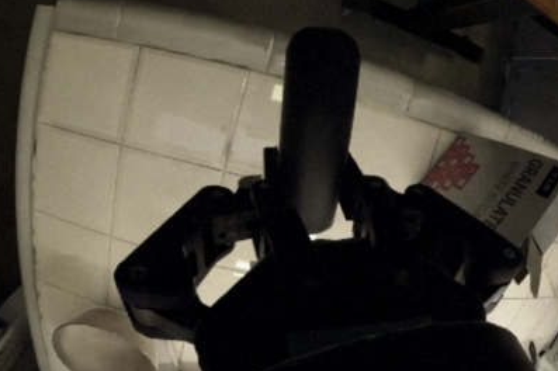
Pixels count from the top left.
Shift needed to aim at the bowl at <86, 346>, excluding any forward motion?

The horizontal and vertical correction to target the bowl at <86, 346> is 261 mm left and 322 mm down.

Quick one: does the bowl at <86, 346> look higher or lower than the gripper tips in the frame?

The bowl at <86, 346> is lower in the frame.

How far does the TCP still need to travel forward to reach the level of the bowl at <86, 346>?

Moving straight along its axis, the tool tip reaches the level of the bowl at <86, 346> after 52 mm.

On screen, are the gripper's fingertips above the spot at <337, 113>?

No.

